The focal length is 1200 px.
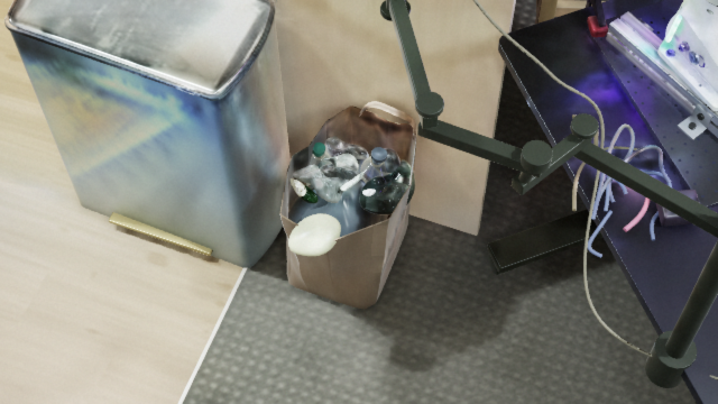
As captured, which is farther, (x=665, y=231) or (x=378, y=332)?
(x=378, y=332)

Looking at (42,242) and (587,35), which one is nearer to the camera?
(587,35)

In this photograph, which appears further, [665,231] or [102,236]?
[102,236]

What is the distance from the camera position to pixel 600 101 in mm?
2064

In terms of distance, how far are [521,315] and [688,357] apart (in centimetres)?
87.9

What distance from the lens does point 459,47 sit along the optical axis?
7.321ft

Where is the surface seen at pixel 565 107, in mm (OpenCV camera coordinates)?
(354, -162, 2059)

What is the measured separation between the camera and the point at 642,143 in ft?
6.623

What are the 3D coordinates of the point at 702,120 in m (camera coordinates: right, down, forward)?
(0.574, -0.136, 2.008)

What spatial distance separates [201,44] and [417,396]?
0.896 meters

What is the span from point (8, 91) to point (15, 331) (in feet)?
2.197

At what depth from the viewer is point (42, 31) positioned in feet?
7.392

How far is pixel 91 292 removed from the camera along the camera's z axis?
271.9 cm

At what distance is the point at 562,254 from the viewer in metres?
2.756

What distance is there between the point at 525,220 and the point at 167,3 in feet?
3.300

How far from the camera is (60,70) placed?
2326mm

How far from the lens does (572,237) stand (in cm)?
266.9

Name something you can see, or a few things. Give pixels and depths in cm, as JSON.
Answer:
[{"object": "crumpled translucent wrappers", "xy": [331, 189], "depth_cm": 245.5}, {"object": "clear bottle", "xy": [373, 172], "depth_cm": 250.4}, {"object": "pale green oval disc", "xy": [315, 241], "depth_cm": 233.5}]
